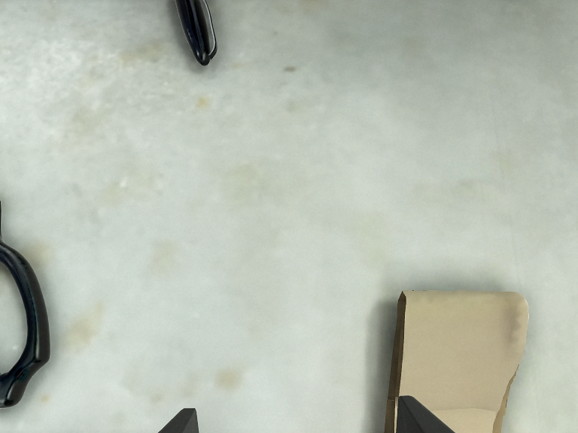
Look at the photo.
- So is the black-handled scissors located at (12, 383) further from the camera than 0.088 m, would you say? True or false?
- True
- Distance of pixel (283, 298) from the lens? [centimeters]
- About 19.9 cm from the camera.
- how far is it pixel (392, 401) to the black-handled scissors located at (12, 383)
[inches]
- Approximately 5.7 in.
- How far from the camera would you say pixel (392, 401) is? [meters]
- 0.181 m or so.
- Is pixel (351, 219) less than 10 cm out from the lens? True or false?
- False
